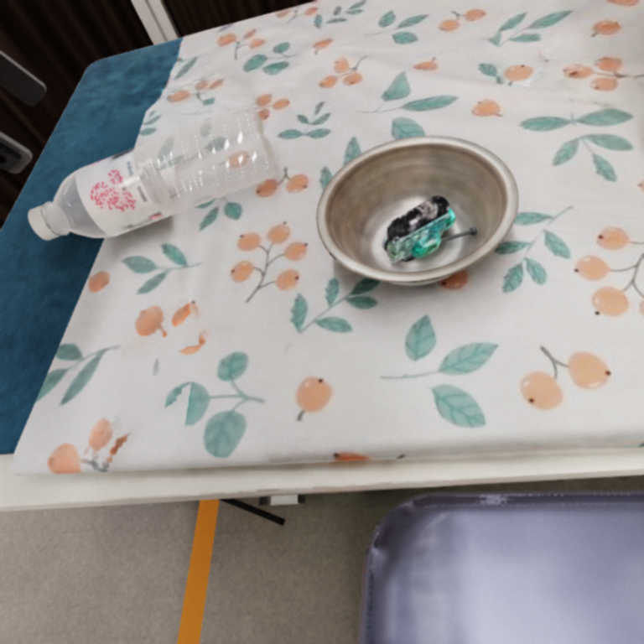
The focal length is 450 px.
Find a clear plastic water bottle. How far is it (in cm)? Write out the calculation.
Position in the image: (124, 195)
Endpoints: (45, 221), (268, 138)
Span in the image = √((268 − 45)² + (221 − 138)²) = 238 px
Physical span ≈ 21.6 cm
Distance from the camera = focal length × physical span ÷ span in the image = 450 × 21.6 ÷ 238 = 40.8 cm
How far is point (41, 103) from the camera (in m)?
0.769
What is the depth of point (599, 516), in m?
0.553
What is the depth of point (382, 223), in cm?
36.2
